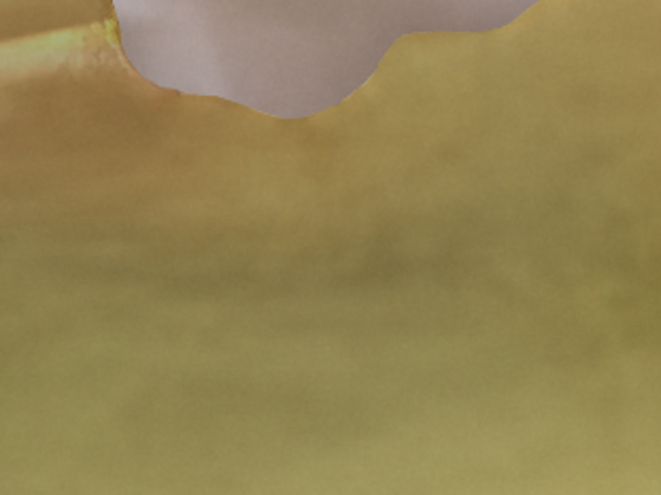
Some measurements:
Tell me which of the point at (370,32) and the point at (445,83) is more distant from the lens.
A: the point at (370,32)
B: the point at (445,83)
A: the point at (370,32)
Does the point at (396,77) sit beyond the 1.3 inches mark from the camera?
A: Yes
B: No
A: Yes
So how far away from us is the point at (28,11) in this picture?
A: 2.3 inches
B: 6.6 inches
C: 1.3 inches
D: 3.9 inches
A: 2.3 inches
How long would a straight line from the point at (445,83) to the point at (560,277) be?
0.4 inches.
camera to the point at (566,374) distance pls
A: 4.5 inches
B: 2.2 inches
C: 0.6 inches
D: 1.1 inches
B: 2.2 inches
